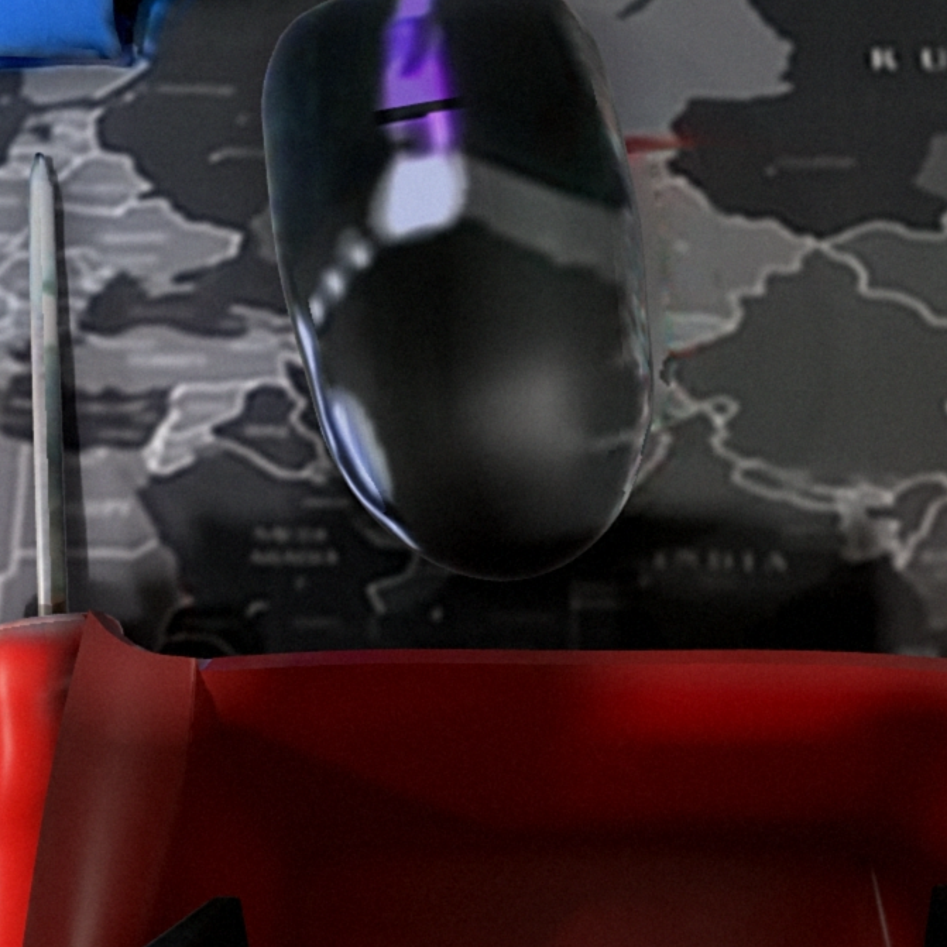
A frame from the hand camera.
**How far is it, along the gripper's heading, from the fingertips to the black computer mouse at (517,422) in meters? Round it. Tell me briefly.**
0.05 m from the fingertips.

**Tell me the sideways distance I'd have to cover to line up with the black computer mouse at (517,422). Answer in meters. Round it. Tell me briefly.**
Probably 0.01 m to the left.

